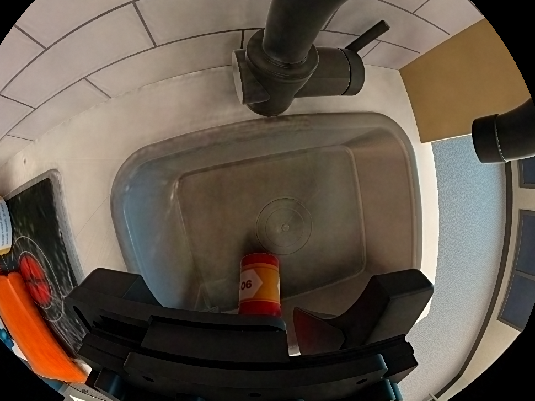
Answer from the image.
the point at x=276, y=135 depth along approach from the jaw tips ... 23 mm.
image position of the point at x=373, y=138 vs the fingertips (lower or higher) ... Higher.
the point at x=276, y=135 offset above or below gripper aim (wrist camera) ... Up by 127 mm.
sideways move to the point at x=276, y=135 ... Right by 11 mm.
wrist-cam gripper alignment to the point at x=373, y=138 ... Right by 100 mm and up by 130 mm.
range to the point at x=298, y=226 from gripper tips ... 89 mm.
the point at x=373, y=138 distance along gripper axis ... 57 mm.
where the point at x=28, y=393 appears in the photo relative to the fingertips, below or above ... Below.
